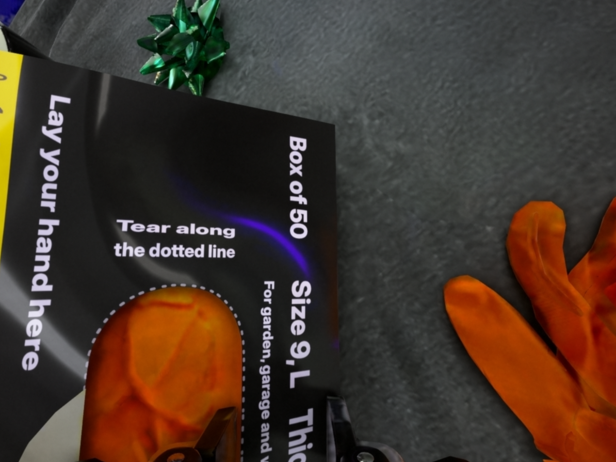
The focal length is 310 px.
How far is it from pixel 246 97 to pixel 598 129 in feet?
0.606

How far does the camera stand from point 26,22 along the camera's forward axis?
1.006 ft

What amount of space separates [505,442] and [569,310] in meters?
0.067

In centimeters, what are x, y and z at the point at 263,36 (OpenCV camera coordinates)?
(-3.0, -13.0, 20.5)

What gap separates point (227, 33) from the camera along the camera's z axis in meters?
0.216

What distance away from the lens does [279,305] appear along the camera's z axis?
11.5 cm

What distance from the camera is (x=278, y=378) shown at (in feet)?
0.365

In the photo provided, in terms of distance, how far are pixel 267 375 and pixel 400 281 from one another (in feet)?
0.274

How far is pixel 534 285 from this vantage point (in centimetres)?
12.9

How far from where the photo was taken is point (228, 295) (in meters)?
0.108

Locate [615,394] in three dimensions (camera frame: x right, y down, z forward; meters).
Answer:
(0.102, 0.054, 0.102)

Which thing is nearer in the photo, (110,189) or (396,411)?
(110,189)

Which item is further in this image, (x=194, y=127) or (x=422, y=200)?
(x=422, y=200)

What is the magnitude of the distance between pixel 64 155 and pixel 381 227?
13.6 centimetres

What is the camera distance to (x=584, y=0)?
0.143 meters

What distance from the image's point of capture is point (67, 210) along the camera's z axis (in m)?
0.092

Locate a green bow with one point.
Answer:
(187, 40)
